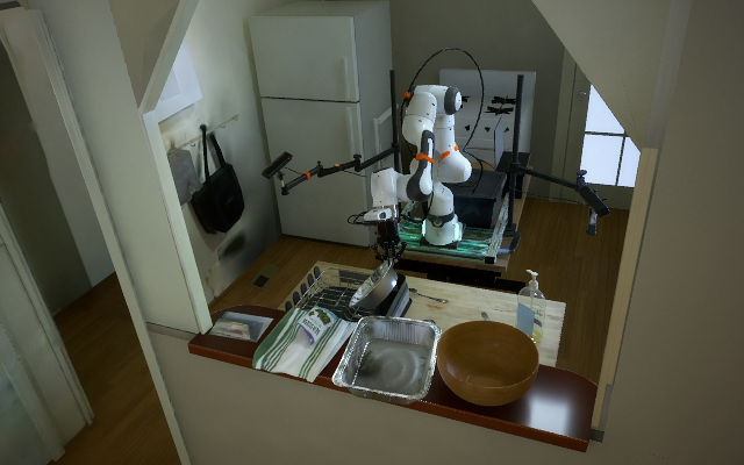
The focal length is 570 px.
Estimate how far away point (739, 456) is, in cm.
132.8
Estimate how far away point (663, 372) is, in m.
1.295
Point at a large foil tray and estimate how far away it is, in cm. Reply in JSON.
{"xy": [387, 350], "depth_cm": 175.4}
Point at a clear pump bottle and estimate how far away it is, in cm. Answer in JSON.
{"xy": [529, 319], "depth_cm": 192.9}
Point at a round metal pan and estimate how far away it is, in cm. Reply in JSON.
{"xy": [373, 293], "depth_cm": 192.8}
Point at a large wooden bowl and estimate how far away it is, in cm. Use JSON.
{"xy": [463, 362], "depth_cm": 164.9}
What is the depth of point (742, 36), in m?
0.934
